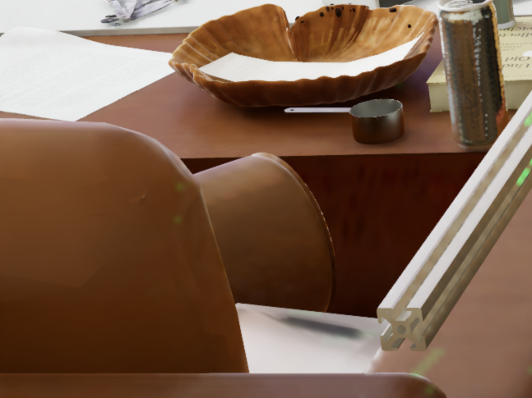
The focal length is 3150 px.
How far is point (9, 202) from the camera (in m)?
1.972
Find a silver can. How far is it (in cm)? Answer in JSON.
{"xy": [474, 29], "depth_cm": 307.5}
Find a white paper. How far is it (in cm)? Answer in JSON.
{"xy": [95, 76], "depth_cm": 349.4}
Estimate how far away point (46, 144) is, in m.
2.000
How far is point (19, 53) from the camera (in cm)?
360.7
